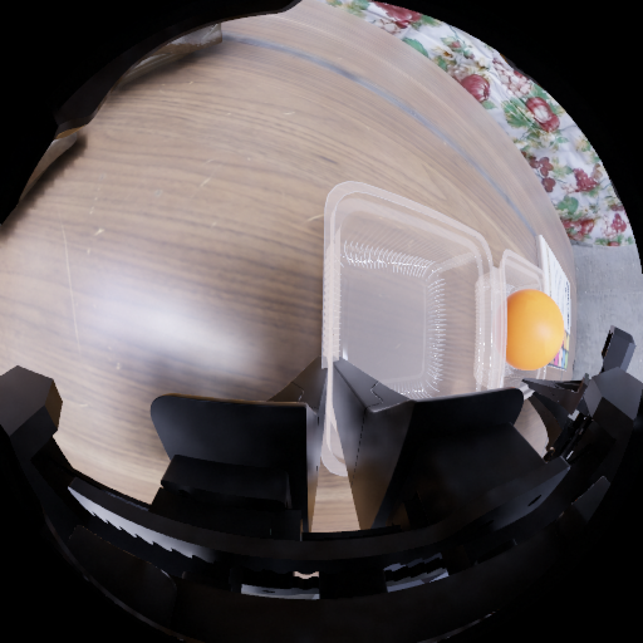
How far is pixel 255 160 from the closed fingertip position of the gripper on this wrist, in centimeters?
12.5

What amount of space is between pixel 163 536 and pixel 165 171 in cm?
15.6

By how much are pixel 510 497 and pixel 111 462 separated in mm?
170

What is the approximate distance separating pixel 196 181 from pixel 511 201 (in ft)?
1.304

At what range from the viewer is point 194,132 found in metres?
0.104

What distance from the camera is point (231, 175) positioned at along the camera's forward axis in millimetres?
115

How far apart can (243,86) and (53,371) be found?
22.5 cm

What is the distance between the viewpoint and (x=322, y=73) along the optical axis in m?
0.138

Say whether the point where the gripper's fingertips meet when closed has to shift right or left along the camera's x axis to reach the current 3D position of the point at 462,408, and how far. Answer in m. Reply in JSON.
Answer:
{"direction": "right", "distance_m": 0.022}

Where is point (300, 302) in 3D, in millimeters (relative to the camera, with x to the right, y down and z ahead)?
(-11, -11, 131)

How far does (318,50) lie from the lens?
136mm

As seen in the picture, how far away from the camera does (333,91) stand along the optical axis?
0.464 ft

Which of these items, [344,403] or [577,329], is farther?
[577,329]

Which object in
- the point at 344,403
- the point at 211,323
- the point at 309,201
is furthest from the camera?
the point at 309,201

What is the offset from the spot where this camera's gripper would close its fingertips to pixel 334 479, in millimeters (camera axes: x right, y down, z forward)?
(6, 84, 29)

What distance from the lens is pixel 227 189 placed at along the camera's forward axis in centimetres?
11.5

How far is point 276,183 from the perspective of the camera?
0.125m

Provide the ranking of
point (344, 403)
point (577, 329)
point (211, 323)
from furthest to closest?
point (577, 329), point (211, 323), point (344, 403)

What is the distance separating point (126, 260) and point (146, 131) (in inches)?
3.52

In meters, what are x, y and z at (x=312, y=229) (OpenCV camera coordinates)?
(-0.005, -0.053, 0.134)

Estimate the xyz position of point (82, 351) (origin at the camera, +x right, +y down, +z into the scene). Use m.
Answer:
(-0.126, 0.016, 0.083)

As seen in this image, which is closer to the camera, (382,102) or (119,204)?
(119,204)

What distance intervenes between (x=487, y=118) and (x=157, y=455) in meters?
0.640

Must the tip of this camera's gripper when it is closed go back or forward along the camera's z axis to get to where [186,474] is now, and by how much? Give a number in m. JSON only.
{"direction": "back", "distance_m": 0.076}

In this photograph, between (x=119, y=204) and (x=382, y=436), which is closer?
(x=382, y=436)

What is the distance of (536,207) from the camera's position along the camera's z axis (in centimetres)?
31.9

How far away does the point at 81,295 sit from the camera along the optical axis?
3.28 inches
